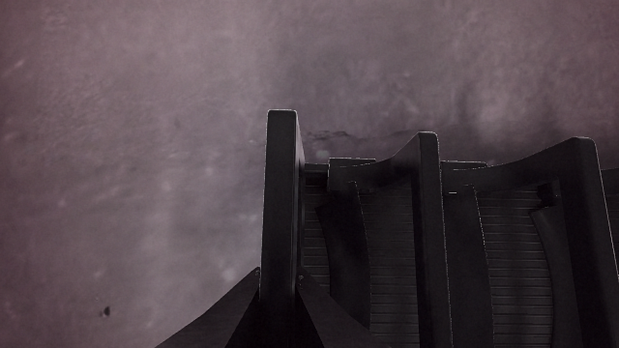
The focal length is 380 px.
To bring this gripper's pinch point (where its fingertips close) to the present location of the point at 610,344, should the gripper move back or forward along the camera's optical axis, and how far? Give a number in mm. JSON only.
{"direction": "back", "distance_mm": 22}

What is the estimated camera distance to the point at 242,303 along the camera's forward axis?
0.10m

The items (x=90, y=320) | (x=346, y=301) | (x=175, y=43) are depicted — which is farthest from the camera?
(x=175, y=43)

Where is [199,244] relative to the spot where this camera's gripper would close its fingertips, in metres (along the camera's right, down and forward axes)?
(-0.053, 0.002, 0.085)

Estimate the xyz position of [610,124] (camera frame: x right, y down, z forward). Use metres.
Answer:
(0.201, -0.033, 0.252)

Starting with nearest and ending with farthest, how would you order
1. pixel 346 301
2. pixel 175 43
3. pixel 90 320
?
pixel 346 301 → pixel 90 320 → pixel 175 43

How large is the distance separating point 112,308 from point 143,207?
57mm

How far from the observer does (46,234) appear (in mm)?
214

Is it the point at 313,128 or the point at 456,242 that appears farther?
the point at 313,128

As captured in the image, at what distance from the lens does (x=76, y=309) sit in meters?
0.21

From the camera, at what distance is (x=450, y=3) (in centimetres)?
26.6

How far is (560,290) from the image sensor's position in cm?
17.6

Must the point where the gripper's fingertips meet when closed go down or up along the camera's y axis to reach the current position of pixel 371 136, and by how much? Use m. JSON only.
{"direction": "up", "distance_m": 0.062}

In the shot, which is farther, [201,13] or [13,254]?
[201,13]

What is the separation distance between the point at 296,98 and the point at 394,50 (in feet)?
0.25

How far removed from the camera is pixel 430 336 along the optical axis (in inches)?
4.29

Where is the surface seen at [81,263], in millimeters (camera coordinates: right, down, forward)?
(-128, 50, 212)

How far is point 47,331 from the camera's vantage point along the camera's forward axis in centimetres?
20.3

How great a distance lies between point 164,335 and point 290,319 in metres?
0.13

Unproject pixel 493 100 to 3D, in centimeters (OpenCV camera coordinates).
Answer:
(12.3, -4.9, 25.1)

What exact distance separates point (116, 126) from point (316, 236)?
0.476ft

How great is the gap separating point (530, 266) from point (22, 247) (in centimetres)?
26.9

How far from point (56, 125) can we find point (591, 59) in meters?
0.35

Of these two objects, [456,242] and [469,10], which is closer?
[456,242]

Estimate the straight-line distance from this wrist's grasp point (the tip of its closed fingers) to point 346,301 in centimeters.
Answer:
4.8

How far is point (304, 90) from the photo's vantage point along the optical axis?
24.4 centimetres

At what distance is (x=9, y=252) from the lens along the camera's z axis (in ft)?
0.69
